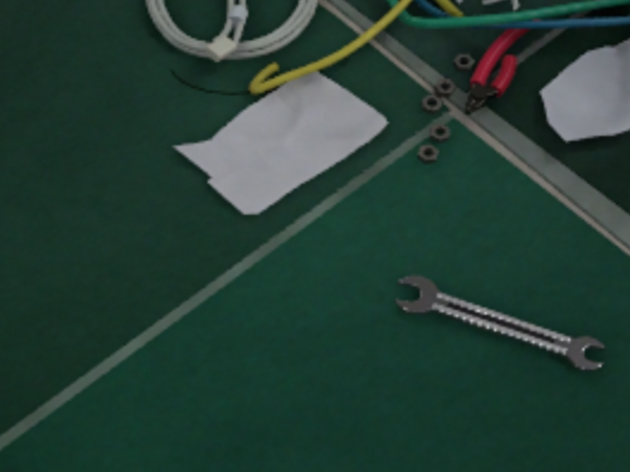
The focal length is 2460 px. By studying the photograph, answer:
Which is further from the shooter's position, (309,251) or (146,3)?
(146,3)

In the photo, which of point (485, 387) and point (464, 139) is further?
point (464, 139)

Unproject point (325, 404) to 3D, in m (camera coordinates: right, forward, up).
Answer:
(0.006, 1.433, -0.098)

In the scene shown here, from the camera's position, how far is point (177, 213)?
1.51 meters

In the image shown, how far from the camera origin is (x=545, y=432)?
143.1cm

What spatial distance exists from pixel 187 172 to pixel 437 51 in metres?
0.19

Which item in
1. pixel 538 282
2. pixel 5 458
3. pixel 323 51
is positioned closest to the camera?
pixel 5 458

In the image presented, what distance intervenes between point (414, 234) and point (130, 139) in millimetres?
189

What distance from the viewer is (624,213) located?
153.2 cm

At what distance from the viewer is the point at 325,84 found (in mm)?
1573

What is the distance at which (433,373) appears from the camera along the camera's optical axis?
57.11 inches

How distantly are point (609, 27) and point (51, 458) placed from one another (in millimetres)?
487

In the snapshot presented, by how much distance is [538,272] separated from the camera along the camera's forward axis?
149.8 cm

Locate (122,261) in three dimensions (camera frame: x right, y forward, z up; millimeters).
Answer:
(-116, 1484, -15)

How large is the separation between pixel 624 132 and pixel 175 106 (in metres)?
0.29

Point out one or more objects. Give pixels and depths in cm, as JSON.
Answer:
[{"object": "white paper", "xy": [602, 75], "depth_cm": 159.1}, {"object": "silver wrench", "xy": [514, 332], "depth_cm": 146.4}]

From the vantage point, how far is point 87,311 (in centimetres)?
146.1

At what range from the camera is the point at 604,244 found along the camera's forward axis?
1.51 meters
